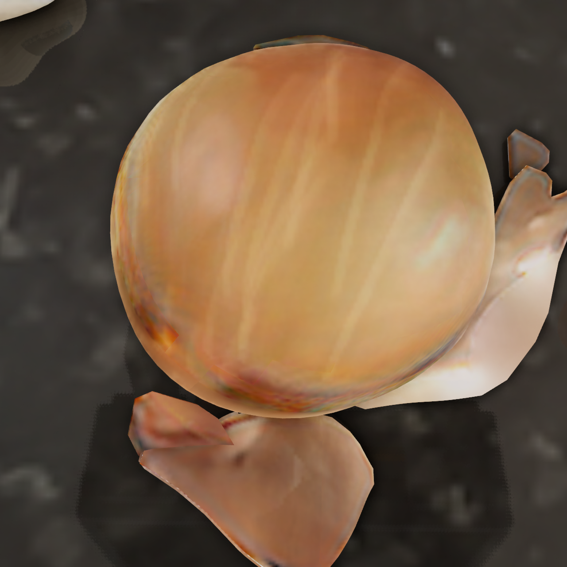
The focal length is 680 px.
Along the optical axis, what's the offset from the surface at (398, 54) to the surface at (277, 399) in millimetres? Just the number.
-49
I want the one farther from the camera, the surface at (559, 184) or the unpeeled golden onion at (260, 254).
surface at (559, 184)
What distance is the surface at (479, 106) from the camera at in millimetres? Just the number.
132
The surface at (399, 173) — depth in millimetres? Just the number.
78
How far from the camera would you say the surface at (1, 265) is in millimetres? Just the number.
131
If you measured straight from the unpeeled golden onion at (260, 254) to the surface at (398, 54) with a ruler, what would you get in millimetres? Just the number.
76
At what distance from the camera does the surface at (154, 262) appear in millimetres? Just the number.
81
